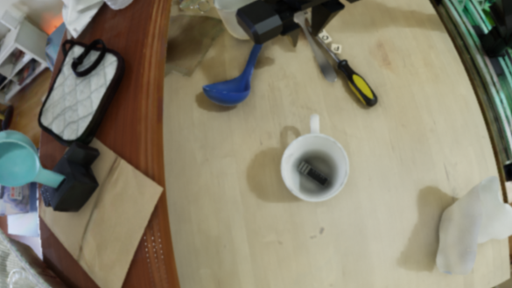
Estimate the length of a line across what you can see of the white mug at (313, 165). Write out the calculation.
Physical size ≈ 8.2 cm
Edges: (294, 140), (335, 194)
Size in the image = sqrt((335 - 294)^2 + (194 - 140)^2) = 68 px
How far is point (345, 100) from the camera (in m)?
0.422
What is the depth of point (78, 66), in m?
0.295
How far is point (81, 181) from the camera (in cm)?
23.5
